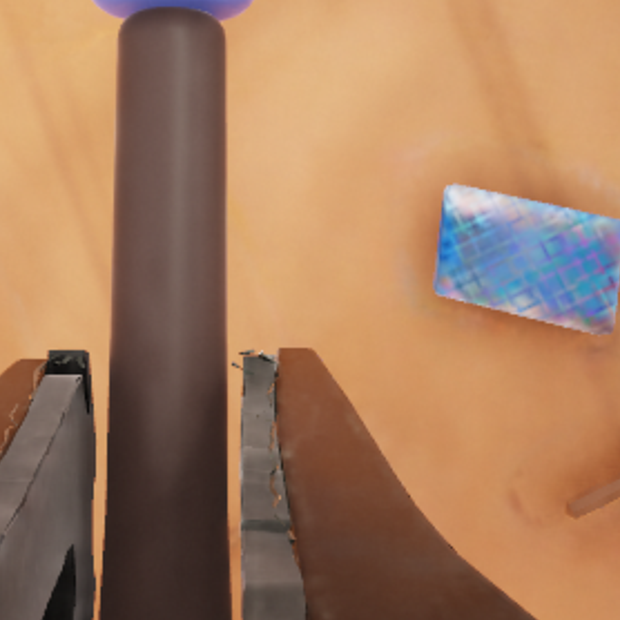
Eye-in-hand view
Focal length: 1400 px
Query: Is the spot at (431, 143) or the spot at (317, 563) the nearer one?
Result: The spot at (317, 563).
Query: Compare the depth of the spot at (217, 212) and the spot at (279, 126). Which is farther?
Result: The spot at (279, 126).
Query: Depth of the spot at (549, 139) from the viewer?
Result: 18.9 cm.
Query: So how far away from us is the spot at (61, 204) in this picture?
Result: 18.7 cm.
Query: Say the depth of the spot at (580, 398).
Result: 19.0 cm.
